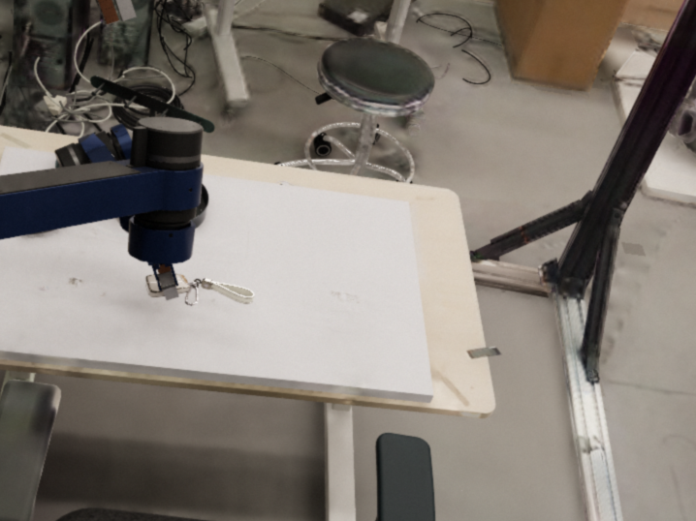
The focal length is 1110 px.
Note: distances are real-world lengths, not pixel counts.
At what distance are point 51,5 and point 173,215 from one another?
6.782 ft

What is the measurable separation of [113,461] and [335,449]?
48.1 cm

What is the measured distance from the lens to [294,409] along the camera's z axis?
261.5 centimetres

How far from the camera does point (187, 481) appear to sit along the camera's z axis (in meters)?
2.409

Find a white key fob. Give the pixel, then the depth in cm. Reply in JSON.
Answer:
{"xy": [233, 292], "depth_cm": 185.8}

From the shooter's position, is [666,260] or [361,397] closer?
[361,397]

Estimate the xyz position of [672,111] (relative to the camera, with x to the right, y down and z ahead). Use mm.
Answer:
(794, -364, 2691)

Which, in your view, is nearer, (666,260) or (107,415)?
(107,415)

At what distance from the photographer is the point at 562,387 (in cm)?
285.6

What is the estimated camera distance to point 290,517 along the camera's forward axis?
240.0cm

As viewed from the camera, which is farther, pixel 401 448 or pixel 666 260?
pixel 666 260

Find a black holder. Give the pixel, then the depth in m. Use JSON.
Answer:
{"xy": [128, 94], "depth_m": 1.998}

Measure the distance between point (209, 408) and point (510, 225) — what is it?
3.850 ft

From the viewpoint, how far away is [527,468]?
2.640 meters

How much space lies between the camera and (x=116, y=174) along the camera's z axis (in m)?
1.164

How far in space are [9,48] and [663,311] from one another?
211.1 cm

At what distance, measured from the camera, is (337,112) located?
351.7 centimetres

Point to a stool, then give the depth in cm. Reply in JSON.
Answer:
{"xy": [396, 72], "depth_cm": 291.3}

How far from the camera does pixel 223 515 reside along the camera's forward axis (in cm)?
236.8

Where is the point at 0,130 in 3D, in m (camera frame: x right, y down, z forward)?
(-0.680, -0.255, 2.164)
